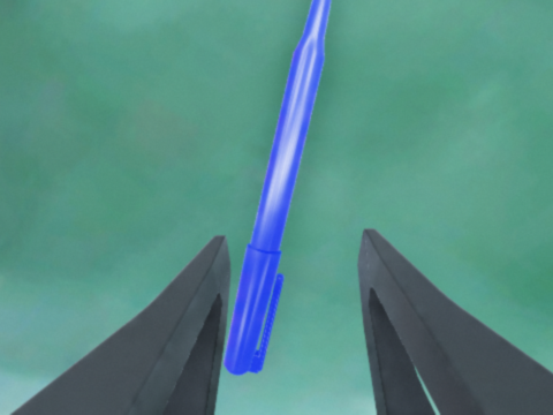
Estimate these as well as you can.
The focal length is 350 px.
Who's closer to the camera, the blue marker pen at <288, 163> or pixel <203, 254>? -> pixel <203, 254>
Estimate depth: pixel <131, 336>. I need it in millimetres. Just the number. -> 55
Out of pixel <294, 91> and pixel <214, 291>, which one is the farther away? -> pixel <294, 91>
Find the depth of pixel <383, 258>. I need it in millimetres. Just the number. -> 72
is pixel <270, 316> further away than 200 millimetres from cam
Answer yes or no. -> no
Estimate depth: pixel <292, 98>. I need it in millimetres. Just the number. -> 111
Give an estimate of the distance between pixel <203, 254> and the blue marker pen at <288, 163>. I need it in millimetres. Just the number. -> 46
